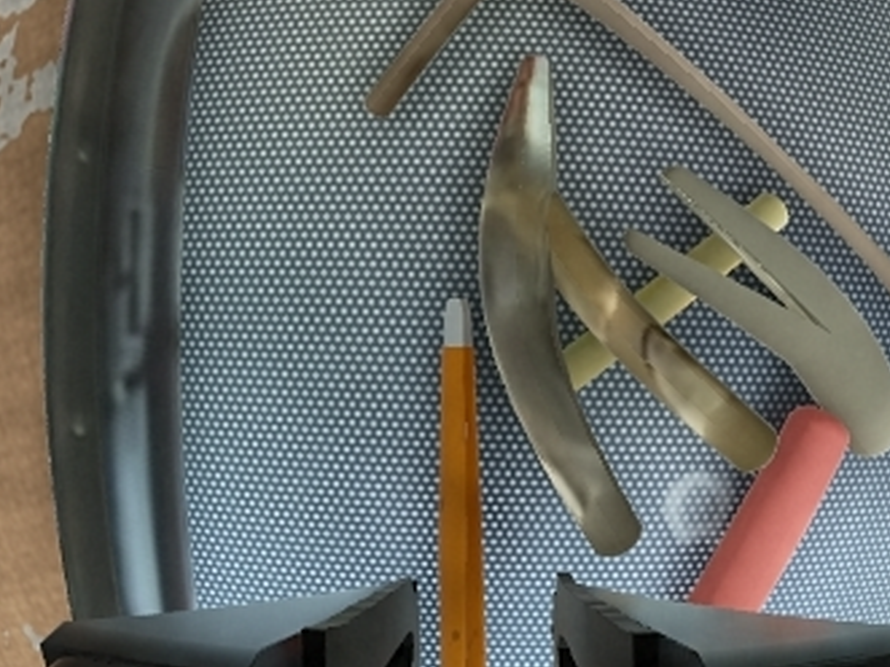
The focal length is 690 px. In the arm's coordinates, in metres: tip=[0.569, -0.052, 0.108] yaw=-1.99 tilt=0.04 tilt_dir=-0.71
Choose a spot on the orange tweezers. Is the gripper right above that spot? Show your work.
Orange tweezers: at (458, 501)
Going straight down, the gripper lands at: (486, 577)
Gap right in the picture ≈ -0.004 m
Gap up in the picture ≈ 0.020 m
Picture right, in the arm's axes = (cos(yaw), sin(yaw)) = (cos(-1.99), sin(-1.99)) = (-0.407, -0.913)
Picture up, in the arm's axes = (-sin(yaw), cos(yaw)) = (0.913, -0.407)
Move = gap right × picture right + gap up × picture up = -0.004 × (-0.407, -0.913) + 0.020 × (0.913, -0.407) = (0.020, -0.004) m
Goal = tip + move = (0.569, -0.052) + (0.020, -0.004) = (0.589, -0.056) m
Length of the move = √(0.020² + (-0.004)²) = 0.02040 m
Lined up (within 0.02 m)? 0.02040 ≥ 0.02, so no
